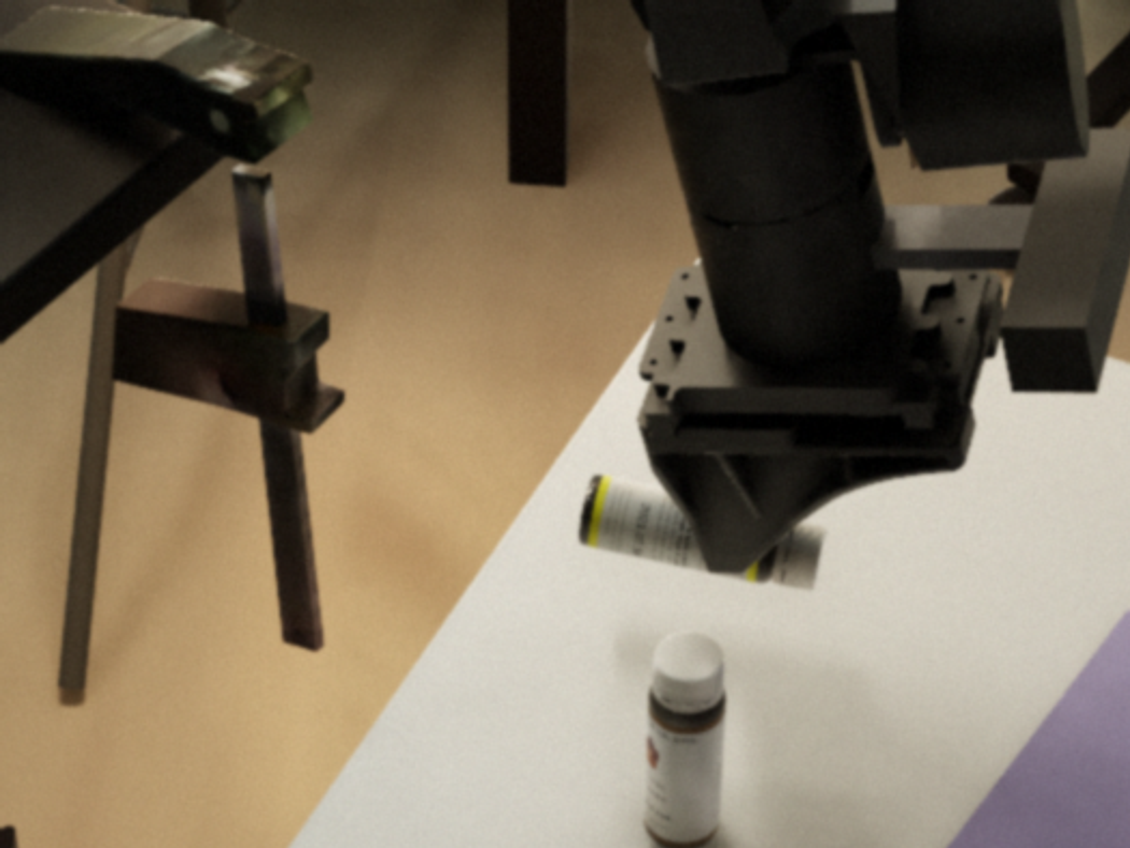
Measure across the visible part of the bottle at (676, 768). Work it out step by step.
Physical size: about 2.4 cm
Endpoints: (645, 767), (723, 771)
Apparent size = sqrt((723 - 645)^2 + (771 - 767)^2) = 78 px
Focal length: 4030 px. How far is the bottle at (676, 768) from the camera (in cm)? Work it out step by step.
Depth = focal length * physical size / apparent size = 4030 * 2.4 / 78 = 124.0 cm
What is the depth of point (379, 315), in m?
2.549
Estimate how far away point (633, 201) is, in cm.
263.5
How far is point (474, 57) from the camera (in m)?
2.739
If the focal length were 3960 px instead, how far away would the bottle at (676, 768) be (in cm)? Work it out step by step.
Depth = focal length * physical size / apparent size = 3960 * 2.4 / 78 = 121.8 cm
